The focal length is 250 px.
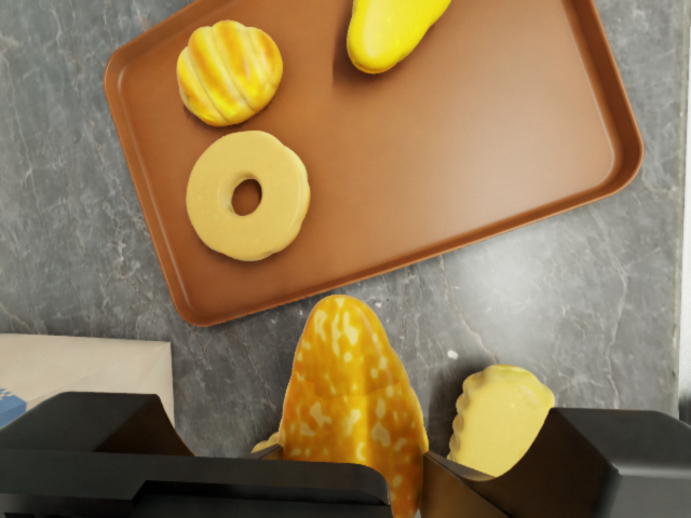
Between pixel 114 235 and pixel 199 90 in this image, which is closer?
pixel 199 90

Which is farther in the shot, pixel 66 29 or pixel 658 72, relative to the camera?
pixel 66 29

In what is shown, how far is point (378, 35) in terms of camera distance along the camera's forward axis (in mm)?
167

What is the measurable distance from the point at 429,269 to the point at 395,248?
3.2 cm

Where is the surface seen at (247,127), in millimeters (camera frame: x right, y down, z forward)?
(-86, -116, 222)

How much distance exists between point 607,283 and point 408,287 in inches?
5.61

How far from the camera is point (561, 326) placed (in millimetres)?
192

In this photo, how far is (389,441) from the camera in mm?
104

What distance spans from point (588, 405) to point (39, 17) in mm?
617

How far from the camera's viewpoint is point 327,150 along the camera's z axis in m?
0.211

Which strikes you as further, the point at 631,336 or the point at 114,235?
the point at 114,235

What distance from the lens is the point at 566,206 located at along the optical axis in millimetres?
176

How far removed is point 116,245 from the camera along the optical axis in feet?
0.832

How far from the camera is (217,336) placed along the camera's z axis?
23.9 cm

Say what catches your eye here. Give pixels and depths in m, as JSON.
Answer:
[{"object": "ring shaped donut", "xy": [292, 185], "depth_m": 0.192}, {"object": "striped oval fake bread", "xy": [243, 63], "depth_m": 0.187}]

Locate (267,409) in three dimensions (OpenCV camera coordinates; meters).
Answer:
(-0.072, 0.139, 0.233)

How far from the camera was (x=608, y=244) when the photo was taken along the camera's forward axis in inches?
7.27

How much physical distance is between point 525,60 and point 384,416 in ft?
0.829
